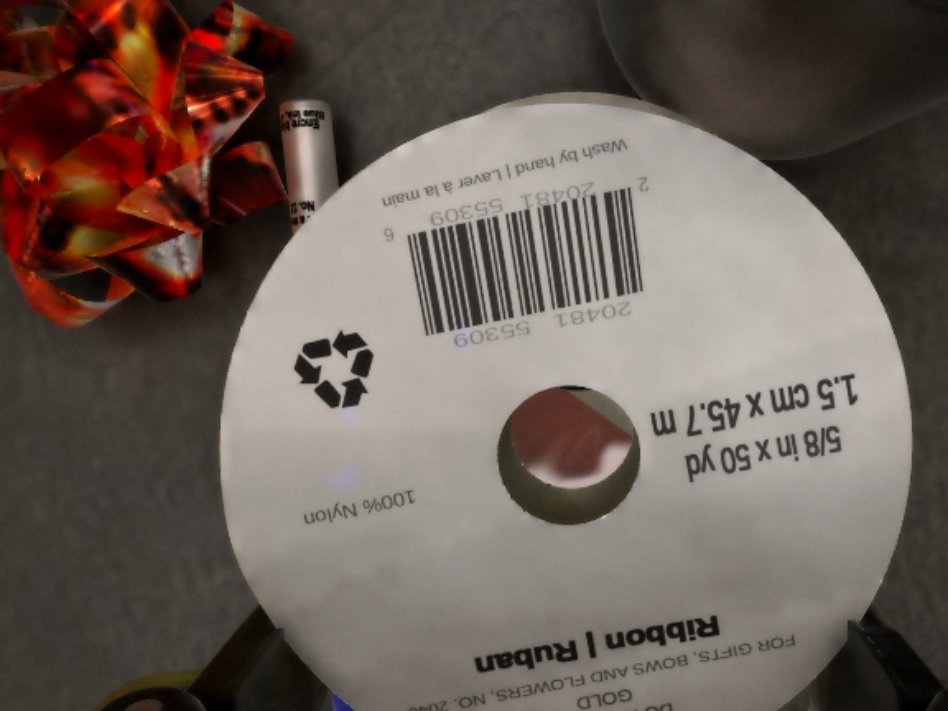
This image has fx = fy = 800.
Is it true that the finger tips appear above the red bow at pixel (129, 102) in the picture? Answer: no
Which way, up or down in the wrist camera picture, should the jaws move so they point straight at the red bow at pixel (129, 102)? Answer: up
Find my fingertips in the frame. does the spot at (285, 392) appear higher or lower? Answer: higher
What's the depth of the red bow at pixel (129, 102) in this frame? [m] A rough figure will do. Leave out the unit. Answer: 0.15
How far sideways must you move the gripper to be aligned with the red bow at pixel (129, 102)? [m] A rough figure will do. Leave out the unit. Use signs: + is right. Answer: -0.08
